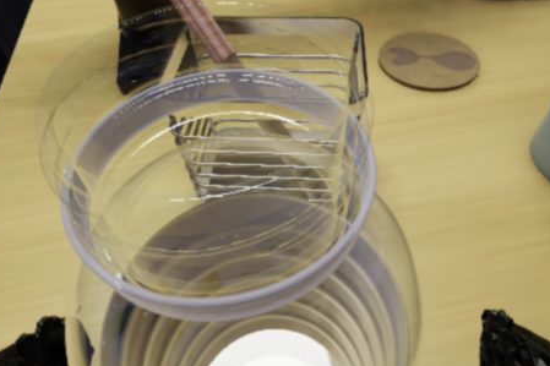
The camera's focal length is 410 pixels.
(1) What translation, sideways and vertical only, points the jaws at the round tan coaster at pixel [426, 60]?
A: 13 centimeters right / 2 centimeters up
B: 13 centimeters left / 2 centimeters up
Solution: A
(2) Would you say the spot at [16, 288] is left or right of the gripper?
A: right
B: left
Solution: B
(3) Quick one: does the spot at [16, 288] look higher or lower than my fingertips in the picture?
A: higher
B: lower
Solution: A
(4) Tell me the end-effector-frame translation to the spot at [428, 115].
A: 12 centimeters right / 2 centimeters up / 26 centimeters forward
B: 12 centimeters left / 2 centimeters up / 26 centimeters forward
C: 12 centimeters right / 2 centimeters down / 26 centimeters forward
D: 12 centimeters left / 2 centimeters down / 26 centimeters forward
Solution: C
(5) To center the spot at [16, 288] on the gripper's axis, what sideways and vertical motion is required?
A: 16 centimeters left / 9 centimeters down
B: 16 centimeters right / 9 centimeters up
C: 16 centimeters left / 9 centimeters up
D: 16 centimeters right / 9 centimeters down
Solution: A
